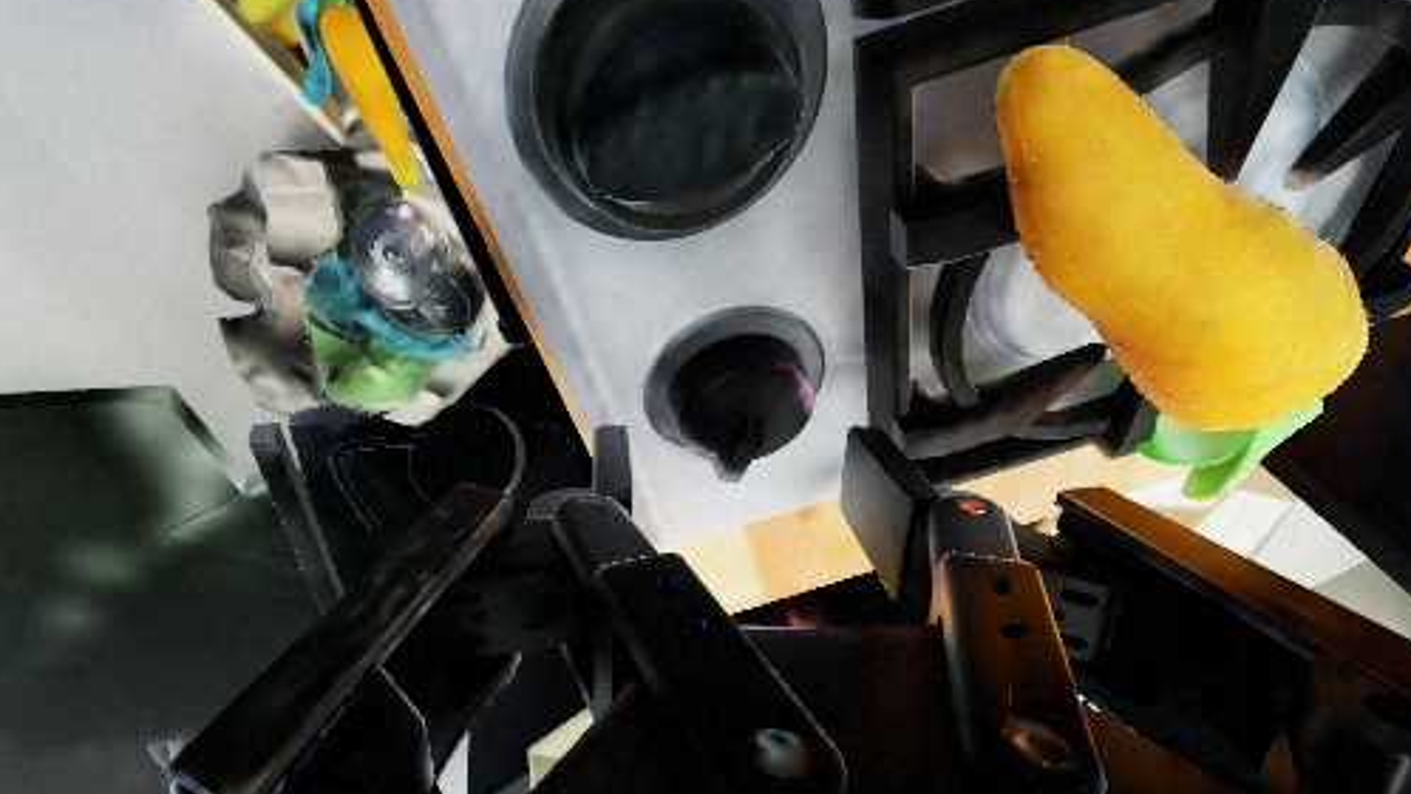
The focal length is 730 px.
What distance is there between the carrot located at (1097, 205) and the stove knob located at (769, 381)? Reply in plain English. As the crow flies, the carrot located at (1097, 205) to the stove knob located at (769, 381) is 0.074 meters.
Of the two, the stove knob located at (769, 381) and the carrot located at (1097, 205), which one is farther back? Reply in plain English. Looking at the stove knob located at (769, 381) and the carrot located at (1097, 205), the one further back is the stove knob.
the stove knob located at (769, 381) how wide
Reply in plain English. The span of the stove knob located at (769, 381) from edge to edge is 0.036 meters.
